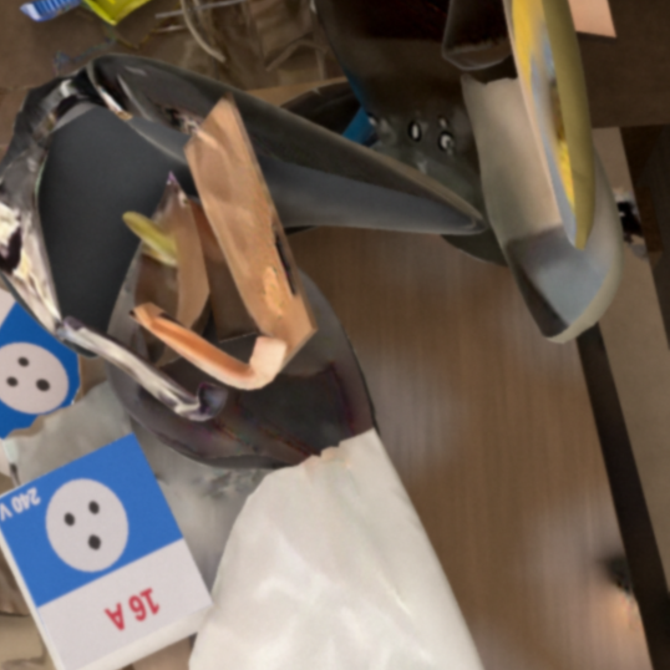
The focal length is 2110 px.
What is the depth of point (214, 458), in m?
0.84
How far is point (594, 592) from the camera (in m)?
0.88
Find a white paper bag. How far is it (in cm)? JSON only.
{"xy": [314, 604], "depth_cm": 80.4}
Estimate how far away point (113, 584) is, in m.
0.83
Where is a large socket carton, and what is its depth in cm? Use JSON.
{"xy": [62, 558], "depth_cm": 83.5}
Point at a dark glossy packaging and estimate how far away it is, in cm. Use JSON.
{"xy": [176, 222], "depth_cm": 85.5}
